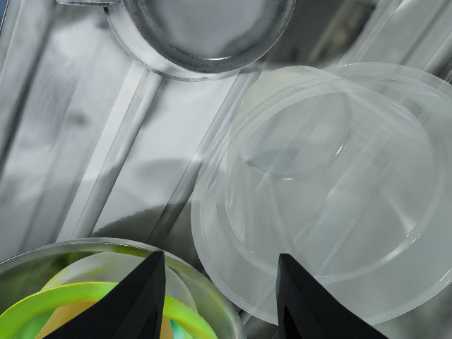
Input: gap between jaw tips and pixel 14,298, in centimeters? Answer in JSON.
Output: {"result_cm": 20.6}
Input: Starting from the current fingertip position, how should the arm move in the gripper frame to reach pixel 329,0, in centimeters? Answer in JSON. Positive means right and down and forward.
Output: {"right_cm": 5.8, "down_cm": -6.6, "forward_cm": 13.8}
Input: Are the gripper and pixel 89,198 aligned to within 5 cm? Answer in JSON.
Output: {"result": false}
